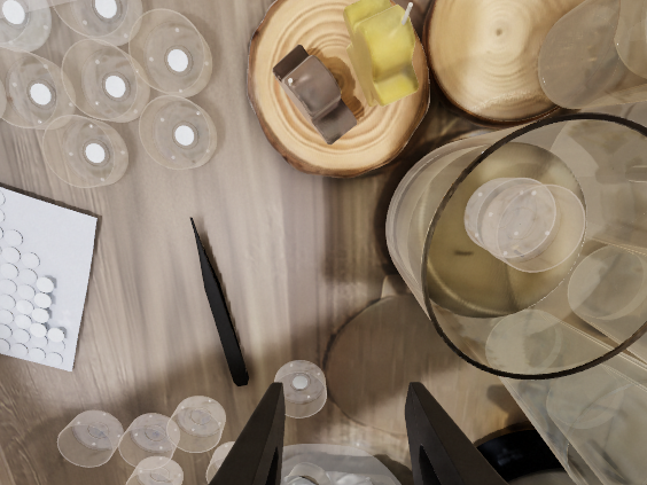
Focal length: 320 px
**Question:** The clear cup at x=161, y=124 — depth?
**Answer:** Roughly 18.3 centimeters from the viewpoint.

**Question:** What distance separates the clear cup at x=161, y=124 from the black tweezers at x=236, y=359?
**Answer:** Estimated: 15.3 centimeters.

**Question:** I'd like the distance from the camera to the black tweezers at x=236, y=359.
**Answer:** Its depth is about 21.7 centimeters.

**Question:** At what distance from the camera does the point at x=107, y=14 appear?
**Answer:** Close to 17.0 centimeters.

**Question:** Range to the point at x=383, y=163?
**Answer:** Close to 18.7 centimeters.

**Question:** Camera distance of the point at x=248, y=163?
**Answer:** Somewhere near 19.2 centimeters.

